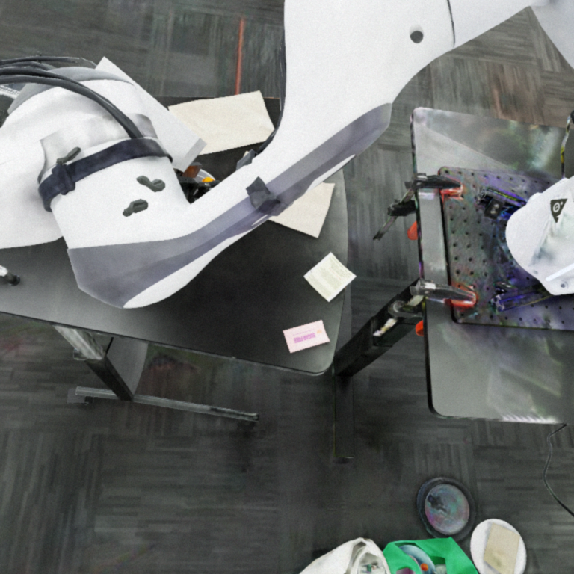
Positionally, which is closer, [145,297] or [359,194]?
[145,297]

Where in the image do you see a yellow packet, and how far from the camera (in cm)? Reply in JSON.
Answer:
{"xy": [337, 276], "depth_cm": 78.4}

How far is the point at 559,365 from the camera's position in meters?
0.817

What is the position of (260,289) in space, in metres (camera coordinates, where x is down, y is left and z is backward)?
(0.004, 0.041, -0.761)

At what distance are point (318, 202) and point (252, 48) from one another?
5.683ft

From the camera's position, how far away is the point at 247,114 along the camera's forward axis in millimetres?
872

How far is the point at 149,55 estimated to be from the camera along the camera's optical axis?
7.074 ft

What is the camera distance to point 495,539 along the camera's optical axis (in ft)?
5.290

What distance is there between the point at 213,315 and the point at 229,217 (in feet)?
1.365

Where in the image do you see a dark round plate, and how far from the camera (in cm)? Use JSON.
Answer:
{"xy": [472, 512], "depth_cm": 163.4}

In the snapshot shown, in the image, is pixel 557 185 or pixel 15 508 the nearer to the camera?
pixel 557 185

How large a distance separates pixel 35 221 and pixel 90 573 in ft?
4.573

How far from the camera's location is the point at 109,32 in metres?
2.169

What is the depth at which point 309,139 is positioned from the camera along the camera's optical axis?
0.309 meters

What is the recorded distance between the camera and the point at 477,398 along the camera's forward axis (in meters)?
0.775

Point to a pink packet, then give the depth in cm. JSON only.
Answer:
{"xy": [305, 340], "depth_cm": 74.0}

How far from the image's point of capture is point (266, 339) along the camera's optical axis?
73.4 cm

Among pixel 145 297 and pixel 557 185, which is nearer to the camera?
pixel 145 297

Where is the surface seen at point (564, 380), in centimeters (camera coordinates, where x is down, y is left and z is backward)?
(15.2, -45.1, -80.8)

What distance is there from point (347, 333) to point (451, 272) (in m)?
0.917
